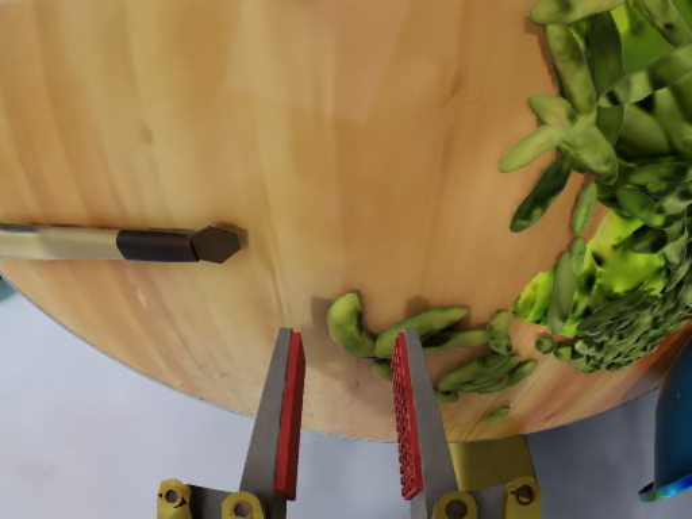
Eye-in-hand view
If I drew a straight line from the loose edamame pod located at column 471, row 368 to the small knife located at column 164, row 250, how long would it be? The loose edamame pod located at column 471, row 368 and the small knife located at column 164, row 250 are 6.6 inches apart.
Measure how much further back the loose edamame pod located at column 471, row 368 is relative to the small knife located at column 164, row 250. The depth offset of the loose edamame pod located at column 471, row 368 relative to the small knife located at column 164, row 250 is 2.3 inches.
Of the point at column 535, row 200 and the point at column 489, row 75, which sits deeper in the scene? Between the point at column 535, row 200 and the point at column 489, row 75, the one lying at greater depth is the point at column 535, row 200.
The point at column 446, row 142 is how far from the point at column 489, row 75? The distance separating the point at column 489, row 75 and the point at column 446, row 142 is roughly 1.1 inches.
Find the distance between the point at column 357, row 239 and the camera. In camera coordinates, the point at column 357, row 239 has a depth of 4.9 inches.
